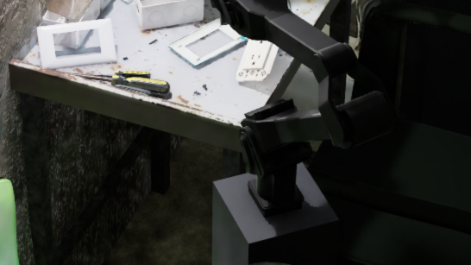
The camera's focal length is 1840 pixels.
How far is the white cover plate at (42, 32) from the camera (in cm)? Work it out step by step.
Real span ≈ 11.9 cm
Edges: (38, 49), (113, 40)
Span in pixels = √((113 - 38)² + (49 - 40)²) = 76 px
Distance = focal length × real span / span in pixels = 1840 × 11.9 / 76 = 288.1 cm
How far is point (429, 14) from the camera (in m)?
3.09
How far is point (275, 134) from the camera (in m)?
2.55
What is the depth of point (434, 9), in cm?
310.3
